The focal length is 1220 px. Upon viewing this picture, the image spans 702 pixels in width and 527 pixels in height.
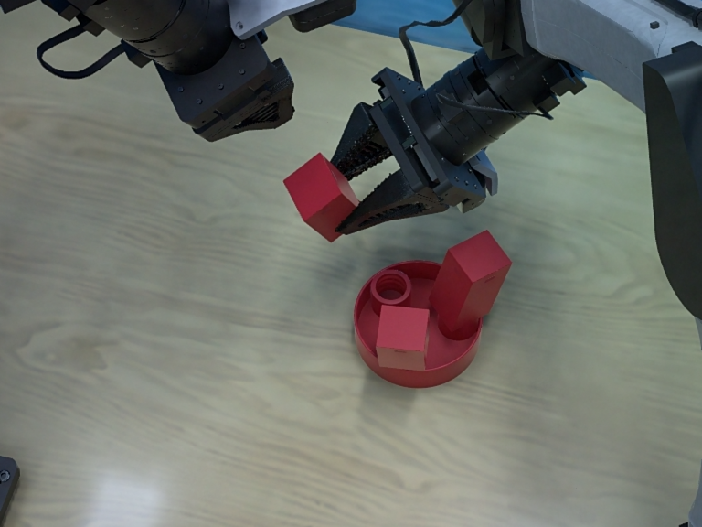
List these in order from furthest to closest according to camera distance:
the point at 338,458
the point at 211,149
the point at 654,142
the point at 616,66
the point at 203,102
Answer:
the point at 211,149 → the point at 338,458 → the point at 203,102 → the point at 616,66 → the point at 654,142

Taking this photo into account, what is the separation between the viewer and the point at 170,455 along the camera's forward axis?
0.933 m

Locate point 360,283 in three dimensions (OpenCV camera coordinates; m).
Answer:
(0.008, 0.016, 1.011)

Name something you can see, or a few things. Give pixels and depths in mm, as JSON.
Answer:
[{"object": "red leg", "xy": [320, 187], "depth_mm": 838}]

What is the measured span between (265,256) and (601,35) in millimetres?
446

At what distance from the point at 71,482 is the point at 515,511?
33.4 centimetres

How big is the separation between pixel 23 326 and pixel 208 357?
0.517 ft

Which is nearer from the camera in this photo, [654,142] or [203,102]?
[654,142]

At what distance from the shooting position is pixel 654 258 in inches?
39.97

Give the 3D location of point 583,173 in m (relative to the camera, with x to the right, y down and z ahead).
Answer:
(0.203, -0.079, 1.065)

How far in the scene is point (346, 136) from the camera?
33.95 inches

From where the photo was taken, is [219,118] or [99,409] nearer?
[219,118]

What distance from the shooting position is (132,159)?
1.088m

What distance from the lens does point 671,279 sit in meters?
0.604

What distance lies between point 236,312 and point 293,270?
6.1 centimetres

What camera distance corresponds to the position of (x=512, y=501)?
904 millimetres

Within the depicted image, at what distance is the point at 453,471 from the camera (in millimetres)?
919

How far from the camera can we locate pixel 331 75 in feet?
3.721
